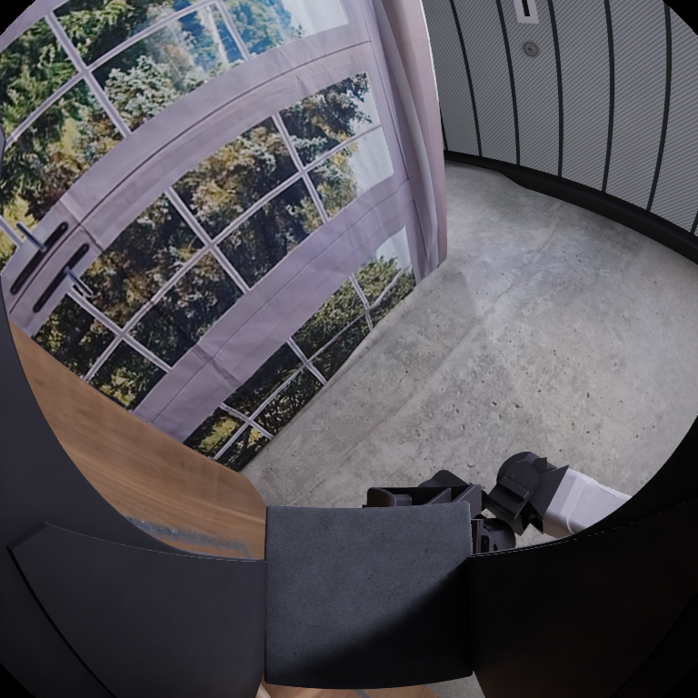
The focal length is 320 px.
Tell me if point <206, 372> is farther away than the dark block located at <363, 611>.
yes
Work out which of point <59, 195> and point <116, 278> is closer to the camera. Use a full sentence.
Measured from the camera, the closer of point <59, 195> and point <116, 278> is point <59, 195>.
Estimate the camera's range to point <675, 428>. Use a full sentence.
The estimated depth of point <675, 428> from the camera is 472 mm.
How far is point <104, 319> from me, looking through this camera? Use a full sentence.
The camera is separated from point <104, 319> by 383 mm.
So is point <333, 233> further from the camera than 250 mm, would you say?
yes
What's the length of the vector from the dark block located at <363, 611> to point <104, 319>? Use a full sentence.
The straight-line distance between the dark block located at <363, 611> and point <104, 319> is 499 mm.
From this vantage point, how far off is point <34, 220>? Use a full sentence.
Point <34, 220> is at a depth of 244 mm.
